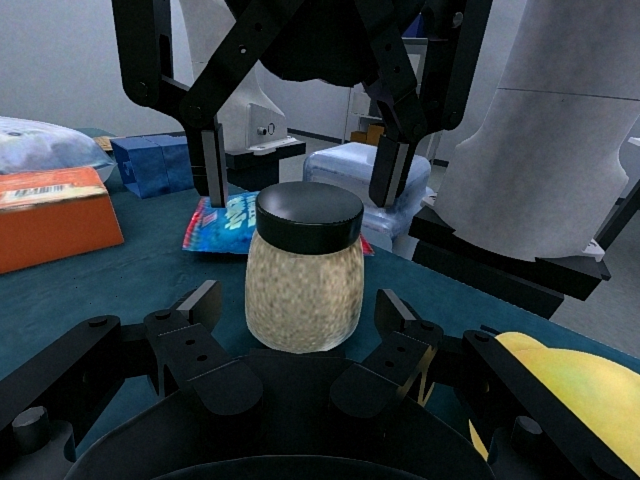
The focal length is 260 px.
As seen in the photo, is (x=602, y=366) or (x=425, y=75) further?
(x=425, y=75)

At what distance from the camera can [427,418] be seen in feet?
0.206

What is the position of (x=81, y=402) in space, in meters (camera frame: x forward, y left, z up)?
(0.074, 0.067, -0.046)

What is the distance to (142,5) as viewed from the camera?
87 mm

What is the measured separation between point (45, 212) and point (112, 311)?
0.338 feet

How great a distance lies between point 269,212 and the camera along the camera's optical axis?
0.129 m

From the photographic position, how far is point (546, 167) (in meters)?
0.227

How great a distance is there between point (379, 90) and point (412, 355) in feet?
0.373

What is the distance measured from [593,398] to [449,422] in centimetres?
7.5

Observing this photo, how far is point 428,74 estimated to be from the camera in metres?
0.135

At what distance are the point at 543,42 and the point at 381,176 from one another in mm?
193

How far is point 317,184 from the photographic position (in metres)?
0.168

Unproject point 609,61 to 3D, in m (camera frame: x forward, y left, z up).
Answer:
(0.188, -0.206, 0.127)

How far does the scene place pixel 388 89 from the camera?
0.113m

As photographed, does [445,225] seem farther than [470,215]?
Yes

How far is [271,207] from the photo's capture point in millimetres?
134
